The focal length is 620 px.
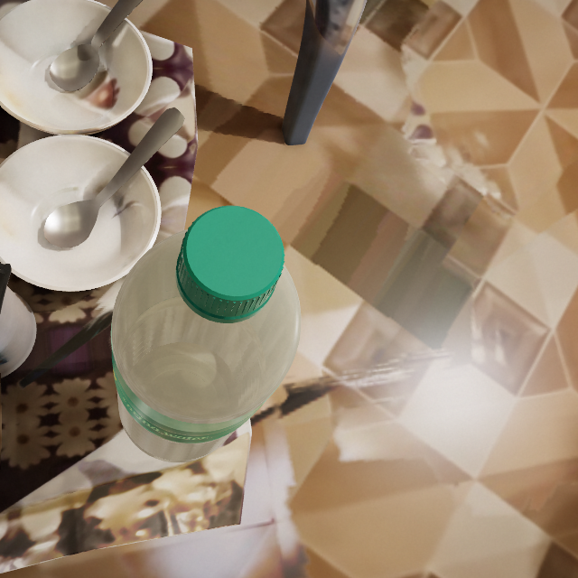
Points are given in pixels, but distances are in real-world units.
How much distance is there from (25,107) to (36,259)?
118 mm

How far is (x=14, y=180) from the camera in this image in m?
0.417

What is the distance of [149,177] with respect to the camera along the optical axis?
42.4cm

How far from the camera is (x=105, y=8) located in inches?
18.01

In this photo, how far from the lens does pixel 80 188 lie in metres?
0.443

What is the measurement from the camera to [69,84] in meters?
0.465

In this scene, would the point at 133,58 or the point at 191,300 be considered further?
the point at 133,58

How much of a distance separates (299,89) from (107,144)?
1.640 feet

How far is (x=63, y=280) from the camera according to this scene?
40.7 cm

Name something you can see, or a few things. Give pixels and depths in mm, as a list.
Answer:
- furniture (328, 18): 737 mm
- spoon (64, 230): 430 mm

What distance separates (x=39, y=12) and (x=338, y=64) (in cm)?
45.4

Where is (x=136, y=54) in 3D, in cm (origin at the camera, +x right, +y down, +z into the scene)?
(-11.4, -17.6, 46.3)

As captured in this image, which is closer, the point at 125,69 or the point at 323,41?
the point at 125,69

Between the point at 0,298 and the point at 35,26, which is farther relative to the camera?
the point at 35,26

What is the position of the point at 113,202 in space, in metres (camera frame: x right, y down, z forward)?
(-0.126, -0.062, 0.445)

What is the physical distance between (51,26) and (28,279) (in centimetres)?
20.6

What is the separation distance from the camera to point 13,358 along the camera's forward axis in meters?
0.389

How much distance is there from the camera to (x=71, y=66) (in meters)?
0.468
